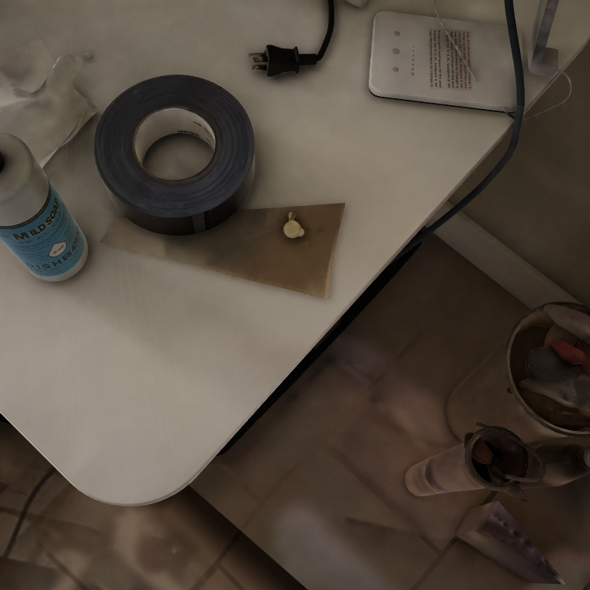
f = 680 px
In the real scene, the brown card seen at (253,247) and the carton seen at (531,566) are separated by 0.861 m, point to point.
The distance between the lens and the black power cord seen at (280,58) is 0.725 m.
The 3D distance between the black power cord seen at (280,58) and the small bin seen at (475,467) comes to 0.610 m.
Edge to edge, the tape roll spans 0.152 m.
